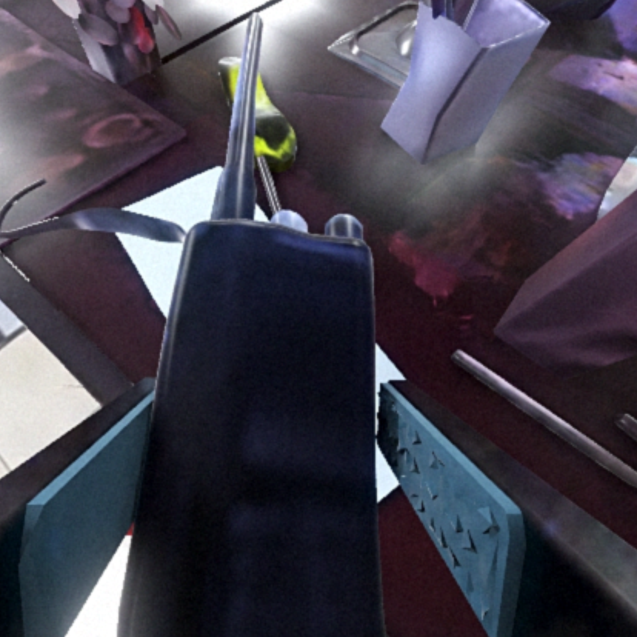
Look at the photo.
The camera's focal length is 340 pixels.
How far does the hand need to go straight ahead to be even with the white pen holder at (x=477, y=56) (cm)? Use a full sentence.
Along the tool axis, the white pen holder at (x=477, y=56) sits beyond the tool tip by 15.4 centimeters.
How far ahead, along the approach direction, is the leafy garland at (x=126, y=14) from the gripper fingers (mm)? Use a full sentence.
The approach-axis offset between the TCP and the leafy garland at (x=126, y=14) is 235 millimeters.
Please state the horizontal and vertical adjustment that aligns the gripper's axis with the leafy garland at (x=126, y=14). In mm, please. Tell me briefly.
The gripper should go 129 millimeters left and 261 millimeters up.
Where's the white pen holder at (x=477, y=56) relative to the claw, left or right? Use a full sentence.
To grasp the white pen holder at (x=477, y=56), the jaws have to slide right.
